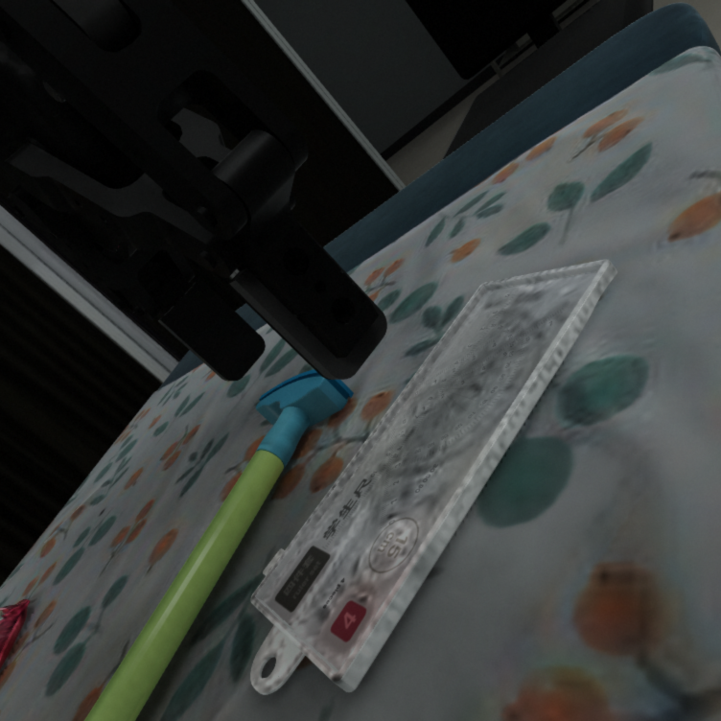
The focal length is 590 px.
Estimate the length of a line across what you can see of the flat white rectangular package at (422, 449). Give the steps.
True size ~ 19.3 cm
Opposite edges: (269, 693), (535, 272)
Size in pixels = sqrt((535 - 269)**2 + (693 - 272)**2) = 498 px
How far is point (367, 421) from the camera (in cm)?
28.8
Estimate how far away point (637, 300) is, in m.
0.20
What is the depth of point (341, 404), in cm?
31.7
